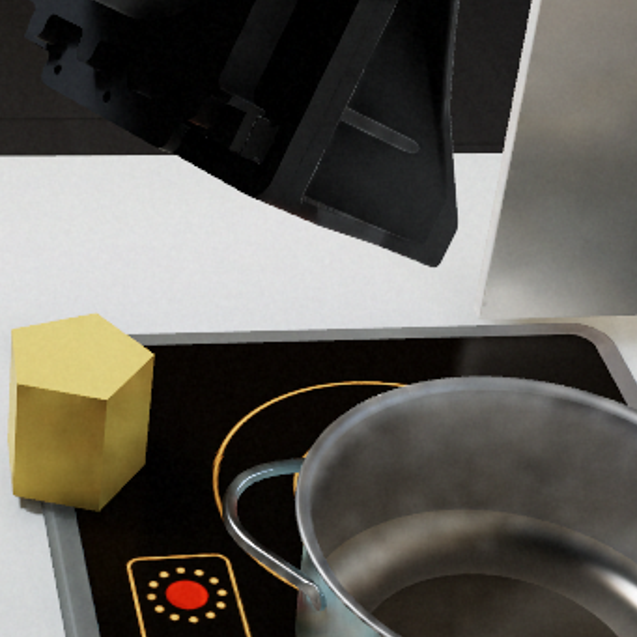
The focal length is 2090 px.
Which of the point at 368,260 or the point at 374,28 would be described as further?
the point at 368,260

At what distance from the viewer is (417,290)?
0.702 meters

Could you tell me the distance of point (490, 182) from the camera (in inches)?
30.18

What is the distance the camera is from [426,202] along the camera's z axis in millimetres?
494

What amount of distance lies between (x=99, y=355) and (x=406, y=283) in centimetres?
15.9

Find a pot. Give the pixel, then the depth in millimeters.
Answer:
(447,591), 573 millimeters

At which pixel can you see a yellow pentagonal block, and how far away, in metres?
(66,460), 0.574 metres

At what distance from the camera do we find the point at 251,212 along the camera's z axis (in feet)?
2.391

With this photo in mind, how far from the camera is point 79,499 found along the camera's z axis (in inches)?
22.88

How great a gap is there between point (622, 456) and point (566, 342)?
116 mm

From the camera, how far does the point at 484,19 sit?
7.004ft

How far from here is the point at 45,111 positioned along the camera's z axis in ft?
6.144

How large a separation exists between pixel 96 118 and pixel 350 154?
4.678 ft

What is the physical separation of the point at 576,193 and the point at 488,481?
0.413ft

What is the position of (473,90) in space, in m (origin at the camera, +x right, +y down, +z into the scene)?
(0.148, -0.217, 2.007)

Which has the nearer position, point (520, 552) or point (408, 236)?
point (408, 236)

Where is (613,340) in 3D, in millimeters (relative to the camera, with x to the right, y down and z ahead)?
(97, 7, 692)

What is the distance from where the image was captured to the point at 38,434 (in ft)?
1.870

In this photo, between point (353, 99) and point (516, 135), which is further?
point (516, 135)
